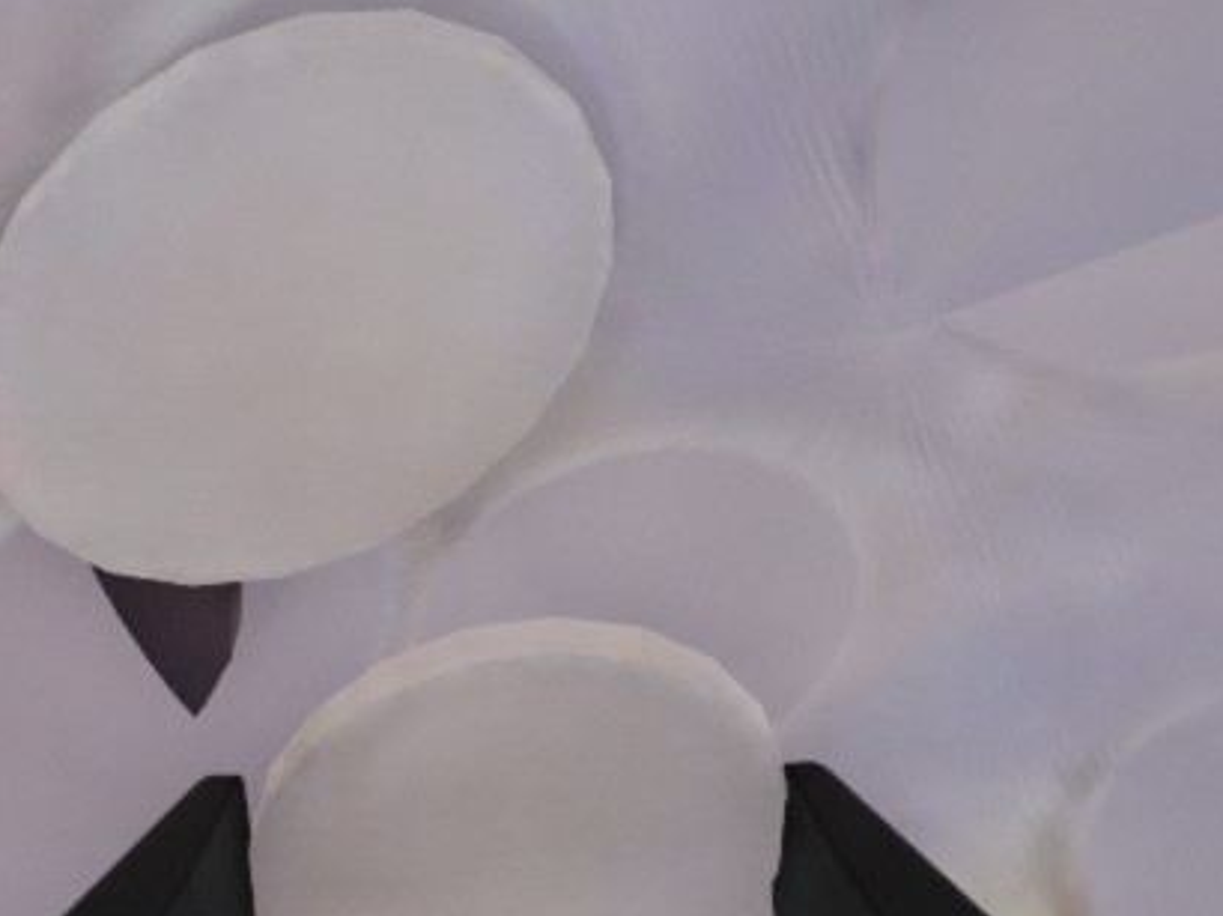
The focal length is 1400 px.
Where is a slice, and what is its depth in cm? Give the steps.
Location: (481, 875)
Opposite edges: (251, 865), (787, 794)
Size in pixels = √((787 - 251)² + (865 - 794)²) = 541 px
Physical size ≈ 4.1 cm
Depth = focal length · physical size / size in pixels = 1400 · 4.1 / 541 = 10.6 cm
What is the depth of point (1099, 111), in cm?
11.0
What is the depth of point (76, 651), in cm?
12.1
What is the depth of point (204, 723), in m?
0.129
